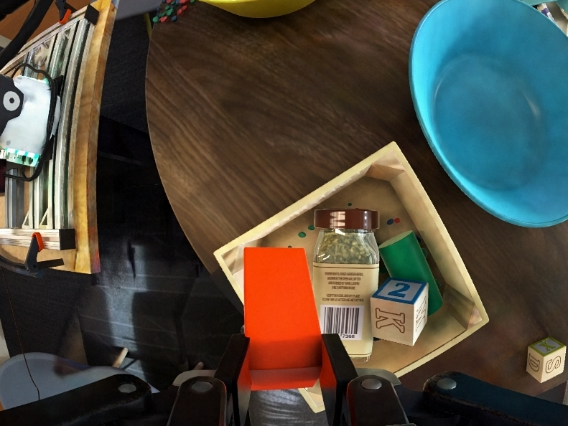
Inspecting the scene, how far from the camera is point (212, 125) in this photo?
0.252 metres

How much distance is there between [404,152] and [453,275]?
0.103 m

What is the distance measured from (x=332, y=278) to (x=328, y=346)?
89mm

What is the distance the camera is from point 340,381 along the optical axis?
0.071 meters

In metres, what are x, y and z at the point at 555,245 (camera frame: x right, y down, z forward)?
(0.250, 0.034, 0.192)

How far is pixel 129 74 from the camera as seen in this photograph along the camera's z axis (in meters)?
1.484

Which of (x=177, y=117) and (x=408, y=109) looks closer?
(x=408, y=109)

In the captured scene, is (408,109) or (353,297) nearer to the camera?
(353,297)

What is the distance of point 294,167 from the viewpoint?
0.782 feet

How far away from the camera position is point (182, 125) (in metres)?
0.258

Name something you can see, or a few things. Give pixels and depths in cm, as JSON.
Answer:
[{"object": "wooden letter block", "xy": [401, 325], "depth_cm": 16.2}, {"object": "blue bowl", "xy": [503, 106], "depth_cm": 20.0}, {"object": "orange-red block", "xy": [284, 307], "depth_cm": 11.5}]

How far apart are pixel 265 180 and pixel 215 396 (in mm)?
197

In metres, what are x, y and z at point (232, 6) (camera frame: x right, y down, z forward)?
(-0.041, -0.162, 0.192)

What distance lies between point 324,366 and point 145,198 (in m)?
1.550

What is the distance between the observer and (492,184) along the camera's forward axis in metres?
0.201

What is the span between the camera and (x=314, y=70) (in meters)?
0.235

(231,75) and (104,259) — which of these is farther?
(104,259)

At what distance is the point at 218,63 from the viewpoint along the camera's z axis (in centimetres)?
25.2
